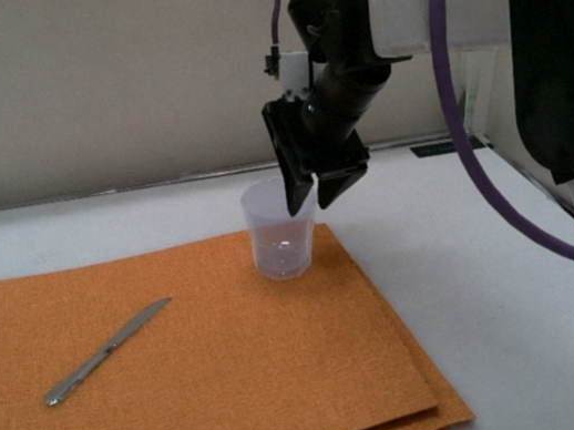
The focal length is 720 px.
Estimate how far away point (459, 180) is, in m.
1.00
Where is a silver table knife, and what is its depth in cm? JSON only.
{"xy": [134, 325], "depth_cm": 75.9}
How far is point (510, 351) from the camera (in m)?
0.72
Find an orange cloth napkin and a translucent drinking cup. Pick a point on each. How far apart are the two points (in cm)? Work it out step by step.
Orange cloth napkin: at (243, 401), depth ≈ 66.3 cm
Translucent drinking cup: at (274, 248), depth ≈ 78.5 cm
Offset in the image plane ≈ 14.7 cm
Depth offset = 78.5 - 66.3 = 12.2 cm
Straight-line distance = √(offset in the image plane² + depth offset²) = √(14.7² + 12.2²) = 19.1 cm
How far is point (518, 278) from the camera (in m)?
0.81
